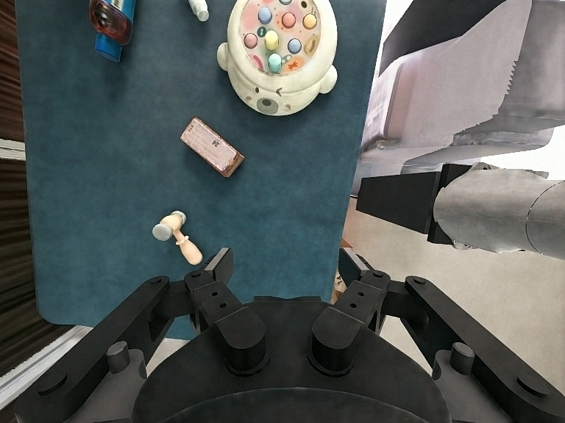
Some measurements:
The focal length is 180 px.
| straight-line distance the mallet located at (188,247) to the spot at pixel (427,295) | 0.402 meters |
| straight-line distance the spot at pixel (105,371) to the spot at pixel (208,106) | 0.426 meters |
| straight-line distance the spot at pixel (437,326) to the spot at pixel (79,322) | 0.714 meters |
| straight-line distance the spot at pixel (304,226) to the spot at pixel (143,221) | 0.362 meters |
